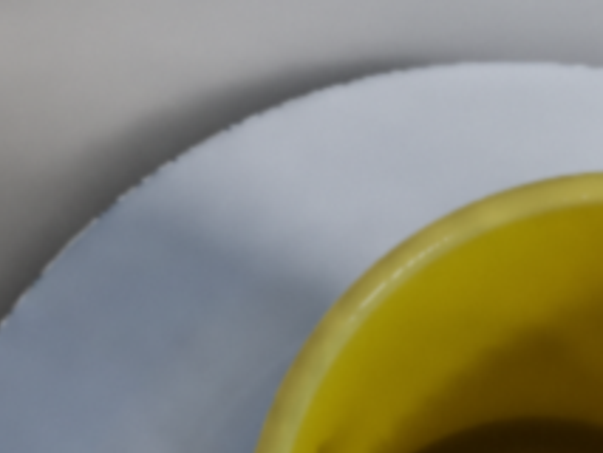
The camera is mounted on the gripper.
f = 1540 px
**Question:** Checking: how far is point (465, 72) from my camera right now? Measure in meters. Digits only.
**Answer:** 0.257

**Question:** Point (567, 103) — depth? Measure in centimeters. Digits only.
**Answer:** 25.7

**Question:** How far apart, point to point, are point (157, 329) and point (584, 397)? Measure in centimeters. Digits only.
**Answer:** 6.8

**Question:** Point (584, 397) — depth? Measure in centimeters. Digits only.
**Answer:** 22.8

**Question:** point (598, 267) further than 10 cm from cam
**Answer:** yes

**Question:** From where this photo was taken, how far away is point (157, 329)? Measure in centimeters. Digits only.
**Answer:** 24.7

